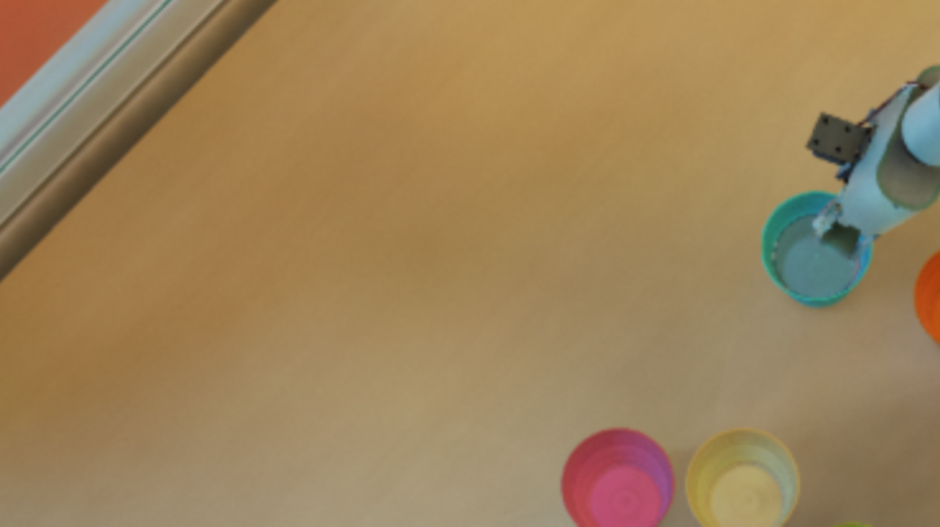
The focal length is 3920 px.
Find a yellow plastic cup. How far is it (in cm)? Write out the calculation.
Location: (734, 474)
Endpoints: (685, 477), (799, 477)
Apparent size = 799 - 685 = 114 px
Real size ≈ 7.7 cm
Distance = focal length · real size / apparent size = 3920 · 7.7 / 114 = 264.8 cm
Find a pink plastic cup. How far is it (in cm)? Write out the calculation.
Location: (635, 472)
Endpoints: (560, 477), (675, 477)
Apparent size = 675 - 560 = 115 px
Real size ≈ 7.8 cm
Distance = focal length · real size / apparent size = 3920 · 7.8 / 115 = 265.9 cm
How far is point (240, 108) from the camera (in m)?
2.82
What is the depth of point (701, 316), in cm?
276.8
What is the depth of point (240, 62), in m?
2.83
